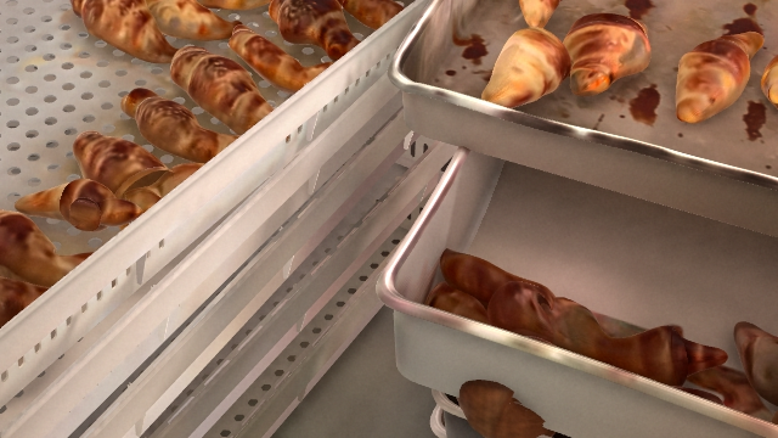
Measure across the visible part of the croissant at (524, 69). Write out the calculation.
Physical size: about 4.1 cm
Endpoints: (498, 56), (559, 87)
Size in pixels = sqrt((559 - 498)^2 + (87 - 56)^2) = 68 px
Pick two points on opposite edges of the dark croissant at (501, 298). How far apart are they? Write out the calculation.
Physical size: about 6.8 cm
Endpoints: (441, 272), (549, 319)
Size in pixels = sqrt((549 - 441)^2 + (319 - 272)^2) = 118 px
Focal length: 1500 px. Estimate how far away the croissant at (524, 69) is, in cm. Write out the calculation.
Depth = focal length * physical size / size in pixels = 1500 * 4.1 / 68 = 90.4 cm
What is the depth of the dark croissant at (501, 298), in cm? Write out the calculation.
Depth = focal length * physical size / size in pixels = 1500 * 6.8 / 118 = 86.4 cm
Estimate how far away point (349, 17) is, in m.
1.062
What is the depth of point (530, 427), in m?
0.791
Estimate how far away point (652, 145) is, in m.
0.816
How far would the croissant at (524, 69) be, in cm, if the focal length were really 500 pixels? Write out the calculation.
Depth = focal length * physical size / size in pixels = 500 * 4.1 / 68 = 30.1 cm
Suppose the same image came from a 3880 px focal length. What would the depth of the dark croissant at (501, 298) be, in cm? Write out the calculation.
Depth = focal length * physical size / size in pixels = 3880 * 6.8 / 118 = 223.6 cm
